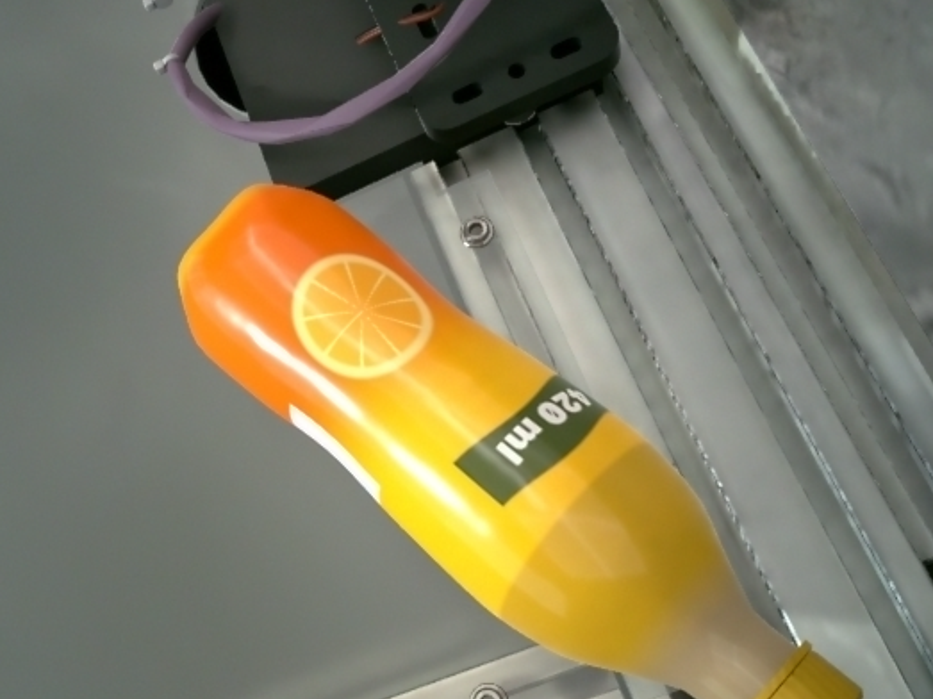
**Question:** How far away from the viewer does the orange juice bottle at pixel [575, 496] sit? In centimeters, please. Tell me briefly.
**Answer:** Roughly 29.1 cm.

**Question:** What is the maximum extent of the orange juice bottle at pixel [575, 496]? In centimeters, please. Tell me briefly.
**Answer:** Maybe 19.7 cm.

**Question:** how wide the orange juice bottle at pixel [575, 496] is? In centimeters, please. Tell me briefly.
**Answer:** Approximately 6.1 cm.

